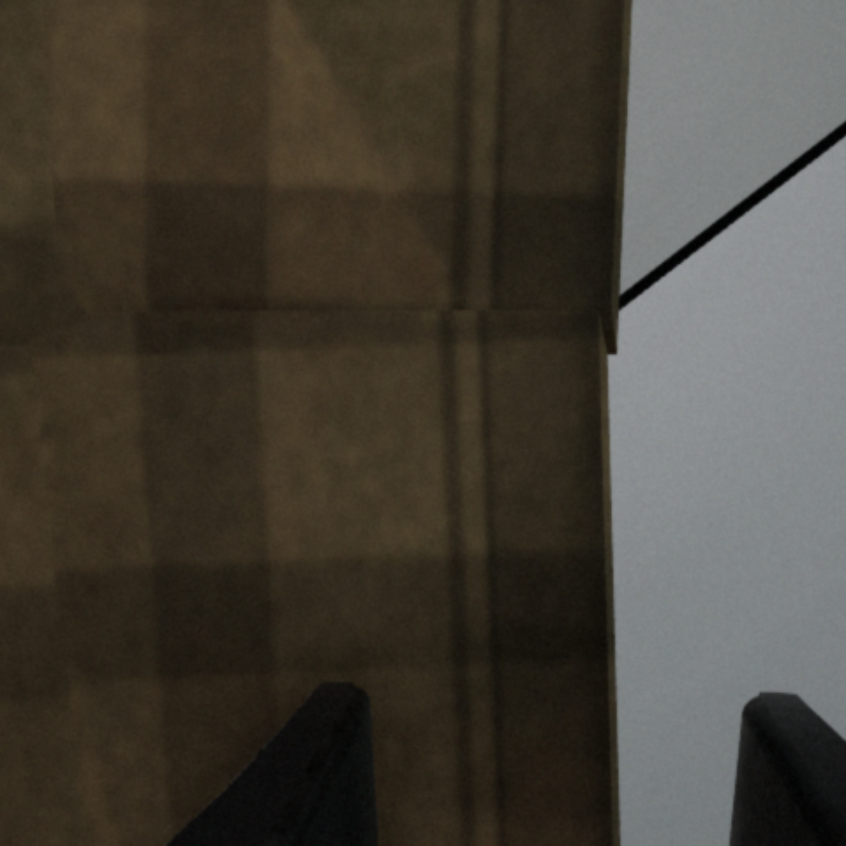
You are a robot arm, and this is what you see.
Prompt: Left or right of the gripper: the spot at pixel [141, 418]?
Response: left

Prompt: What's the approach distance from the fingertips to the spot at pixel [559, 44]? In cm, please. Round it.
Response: 3

